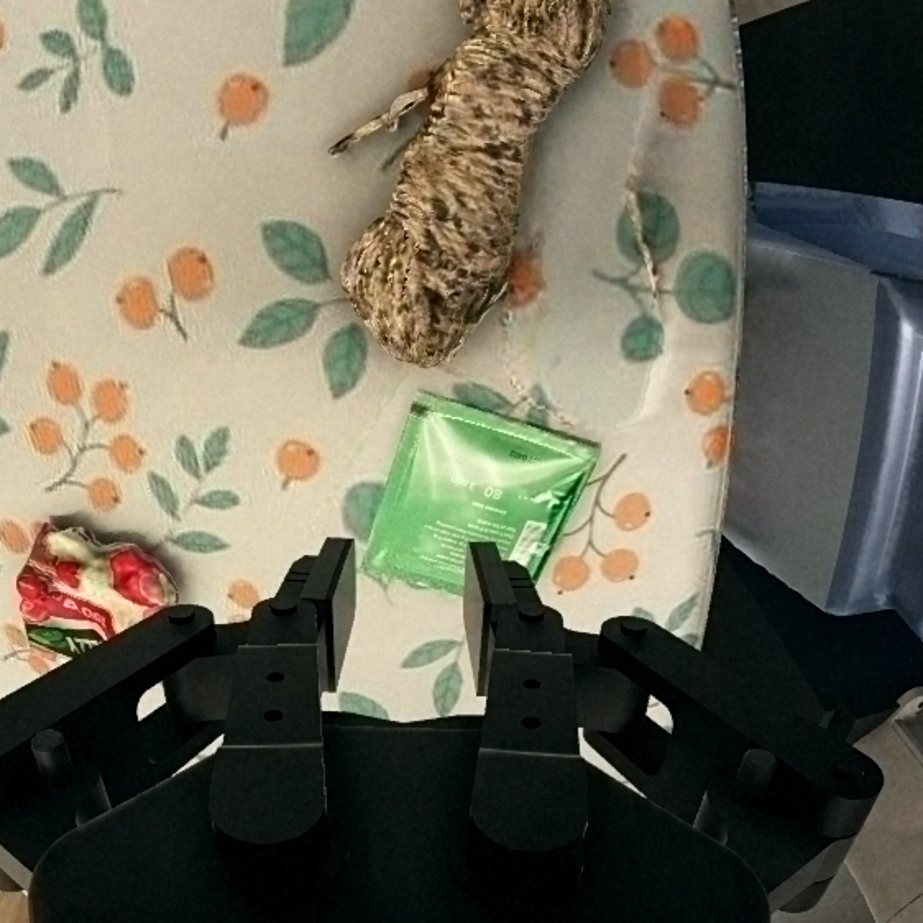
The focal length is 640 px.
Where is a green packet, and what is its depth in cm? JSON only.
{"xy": [536, 486], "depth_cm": 29.2}
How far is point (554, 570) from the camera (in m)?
0.325
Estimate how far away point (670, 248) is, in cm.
25.1
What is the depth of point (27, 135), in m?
0.220
